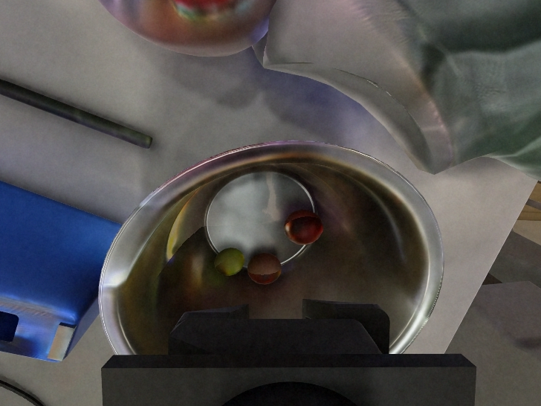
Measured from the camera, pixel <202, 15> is 96 mm away.
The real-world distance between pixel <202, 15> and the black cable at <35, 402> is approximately 402 mm.
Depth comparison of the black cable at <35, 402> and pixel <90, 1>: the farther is the black cable at <35, 402>.
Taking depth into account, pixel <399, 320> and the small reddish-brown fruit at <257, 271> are 109 mm apart.
